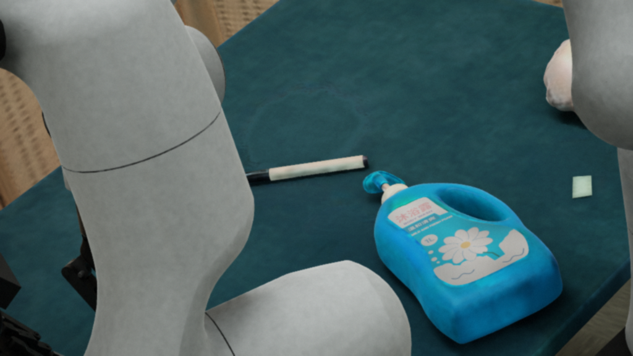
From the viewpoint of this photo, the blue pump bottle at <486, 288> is 1.70 m away.
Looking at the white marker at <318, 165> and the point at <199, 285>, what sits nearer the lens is the point at <199, 285>.
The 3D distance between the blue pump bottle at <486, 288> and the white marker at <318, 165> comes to 0.37 m.
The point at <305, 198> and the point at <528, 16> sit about 0.41 m from each other.
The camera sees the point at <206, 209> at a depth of 1.12 m.
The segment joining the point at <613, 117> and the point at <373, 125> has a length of 0.72 m.
